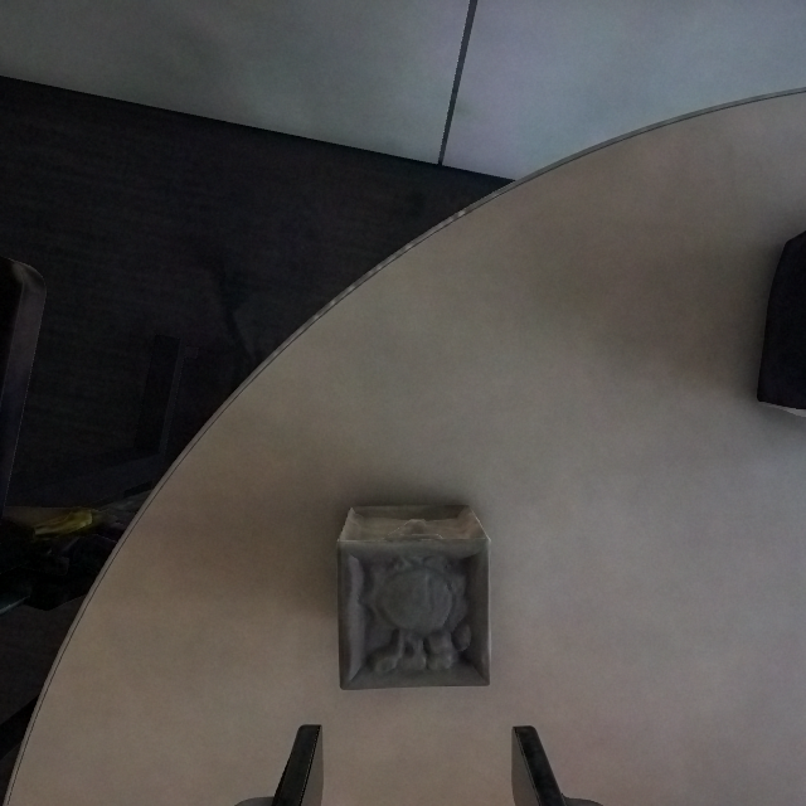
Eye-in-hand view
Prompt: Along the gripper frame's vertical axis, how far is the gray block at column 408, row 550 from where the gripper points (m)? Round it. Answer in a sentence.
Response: In the gripper's own frame, the vertical correction needed to align with the gray block at column 408, row 550 is 0.05 m up.

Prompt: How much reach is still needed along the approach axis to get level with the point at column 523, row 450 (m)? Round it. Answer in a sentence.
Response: The forward distance from the fingertips along the gripper's pointing direction to the point at column 523, row 450 is 0.08 m.

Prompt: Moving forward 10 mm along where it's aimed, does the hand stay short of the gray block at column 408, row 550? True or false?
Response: true

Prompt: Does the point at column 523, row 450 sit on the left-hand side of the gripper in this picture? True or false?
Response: false

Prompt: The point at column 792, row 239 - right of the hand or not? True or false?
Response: true

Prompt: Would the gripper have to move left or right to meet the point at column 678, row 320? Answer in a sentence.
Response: The lateral correction needed for the point at column 678, row 320 is to the right.

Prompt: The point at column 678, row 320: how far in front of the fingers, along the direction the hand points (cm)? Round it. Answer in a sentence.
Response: Only counting the approach direction, the point at column 678, row 320 is forward of the fingertip plane by 8 cm.

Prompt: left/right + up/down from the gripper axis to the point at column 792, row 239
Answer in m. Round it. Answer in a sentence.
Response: To line the gripper up with the point at column 792, row 239 in its own frame, it should move 0.17 m right and 0.18 m up.

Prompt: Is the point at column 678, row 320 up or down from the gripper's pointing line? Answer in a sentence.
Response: To aim directly at the point at column 678, row 320, the end effector must shift, in its own frame, up.

